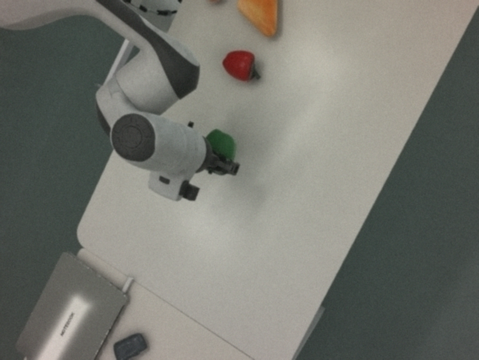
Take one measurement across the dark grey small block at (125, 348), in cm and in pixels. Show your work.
Physical size ≈ 8.2 cm
Edge pixels: (114, 354), (145, 340)
Apparent size = √((145 − 114)² + (354 − 340)²) = 34 px
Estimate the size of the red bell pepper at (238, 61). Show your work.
Physical size ≈ 7.0 cm
Edge pixels: (235, 50), (245, 82)
Apparent size = √((245 − 235)² + (82 − 50)²) = 34 px
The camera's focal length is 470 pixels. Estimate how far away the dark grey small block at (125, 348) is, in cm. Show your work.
Distance = focal length × physical size / apparent size = 470 × 8.2 / 34 = 113.4 cm
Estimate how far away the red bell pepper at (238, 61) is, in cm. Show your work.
Distance = focal length × physical size / apparent size = 470 × 7.0 / 34 = 96.8 cm
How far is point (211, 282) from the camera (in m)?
1.061
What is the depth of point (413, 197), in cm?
173.1
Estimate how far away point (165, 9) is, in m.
1.477
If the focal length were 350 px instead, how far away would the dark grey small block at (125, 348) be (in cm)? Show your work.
Distance = focal length × physical size / apparent size = 350 × 8.2 / 34 = 84.4 cm
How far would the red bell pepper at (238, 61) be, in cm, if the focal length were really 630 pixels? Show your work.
Distance = focal length × physical size / apparent size = 630 × 7.0 / 34 = 129.7 cm
